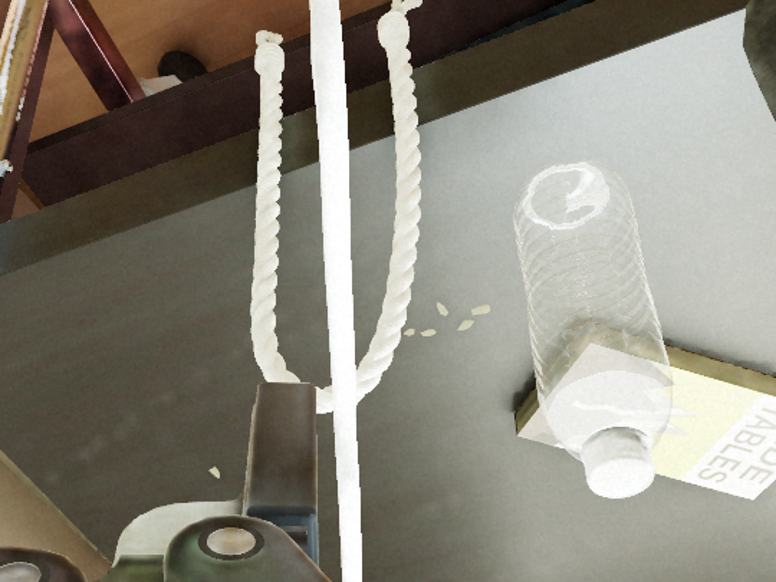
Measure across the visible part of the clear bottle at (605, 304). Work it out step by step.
True size ≈ 5.9 cm
Opposite edges: (529, 318), (652, 296)
Apparent size = √((652 − 529)² + (318 − 296)²) = 125 px
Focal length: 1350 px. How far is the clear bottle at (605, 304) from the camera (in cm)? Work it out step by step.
Distance from the camera = focal length × true size / apparent size = 1350 × 5.9 / 125 = 63.7 cm
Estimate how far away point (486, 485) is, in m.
0.923
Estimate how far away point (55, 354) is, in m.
0.838
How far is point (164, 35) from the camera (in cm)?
118.7
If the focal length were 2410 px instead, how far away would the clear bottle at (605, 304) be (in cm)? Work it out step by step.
Distance from the camera = focal length × true size / apparent size = 2410 × 5.9 / 125 = 113.8 cm
